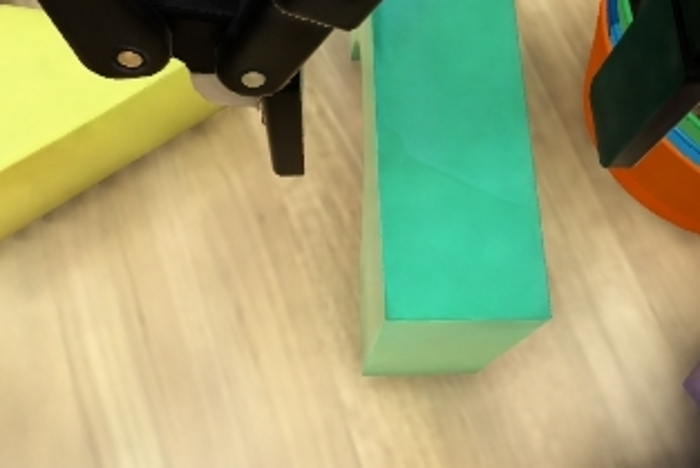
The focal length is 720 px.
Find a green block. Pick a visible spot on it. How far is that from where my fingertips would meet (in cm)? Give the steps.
Where the fingertips would meet: pixel (445, 145), depth ~ 16.7 cm
Green block: pixel (446, 108), depth ~ 17.3 cm
Ahead = object depth - fingertip depth = 17.3 - 16.7 = 0.6 cm
Right of the fingertips ~ 0.1 cm
Down from the fingertips ~ -1.0 cm
Total distance = sqrt(ahead**2 + right**2 + down**2) = sqrt(0.6**2 + 0.1**2 + (-1.0)**2) = 1.2 cm
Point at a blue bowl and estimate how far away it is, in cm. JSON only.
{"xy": [694, 148], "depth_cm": 19.0}
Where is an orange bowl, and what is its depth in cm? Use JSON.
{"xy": [698, 204], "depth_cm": 21.4}
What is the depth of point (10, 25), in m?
0.225
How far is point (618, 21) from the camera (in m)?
0.202
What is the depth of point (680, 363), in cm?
22.9
